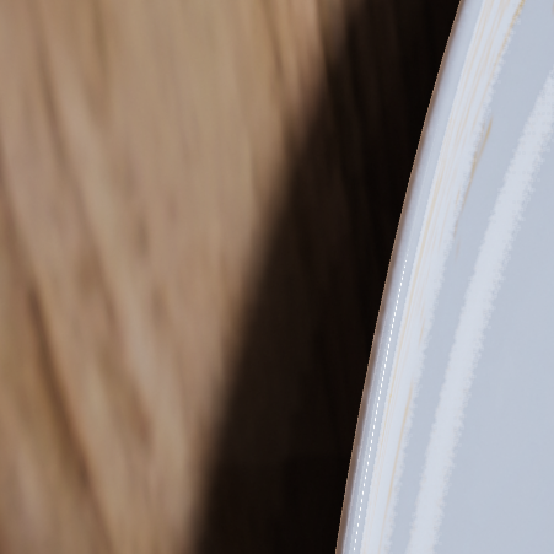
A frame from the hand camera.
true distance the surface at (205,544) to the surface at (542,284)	7.5 cm
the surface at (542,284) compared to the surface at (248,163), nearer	the surface at (248,163)
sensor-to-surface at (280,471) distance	11.8 cm
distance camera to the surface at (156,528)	10.2 cm
